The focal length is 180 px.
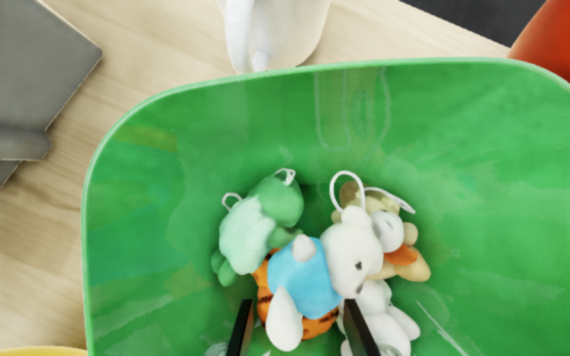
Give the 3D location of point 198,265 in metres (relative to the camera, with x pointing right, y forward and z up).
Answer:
(-0.054, 0.111, -0.054)

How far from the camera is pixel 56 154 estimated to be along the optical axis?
5.88 inches

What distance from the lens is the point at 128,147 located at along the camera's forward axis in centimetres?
7.1

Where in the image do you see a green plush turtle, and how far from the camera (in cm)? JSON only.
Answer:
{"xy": [267, 223], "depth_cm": 10.6}

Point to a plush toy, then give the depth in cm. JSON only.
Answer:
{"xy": [337, 254], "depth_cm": 9.1}

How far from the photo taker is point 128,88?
5.84 inches

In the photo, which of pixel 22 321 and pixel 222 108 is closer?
pixel 222 108

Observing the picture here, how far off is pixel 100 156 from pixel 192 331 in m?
0.11

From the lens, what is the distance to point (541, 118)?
73mm

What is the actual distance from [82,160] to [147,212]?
0.411ft

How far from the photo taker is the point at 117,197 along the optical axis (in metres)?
0.07

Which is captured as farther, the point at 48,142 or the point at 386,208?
the point at 48,142

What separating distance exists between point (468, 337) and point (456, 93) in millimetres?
140

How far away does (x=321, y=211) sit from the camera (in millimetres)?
144

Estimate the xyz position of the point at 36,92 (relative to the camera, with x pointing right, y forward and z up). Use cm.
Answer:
(-17.7, 12.8, 6.1)

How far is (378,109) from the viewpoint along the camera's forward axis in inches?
3.48

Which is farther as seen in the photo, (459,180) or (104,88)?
(104,88)

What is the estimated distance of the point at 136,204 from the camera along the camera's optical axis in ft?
0.27

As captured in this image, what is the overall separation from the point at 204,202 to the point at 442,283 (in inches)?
6.44
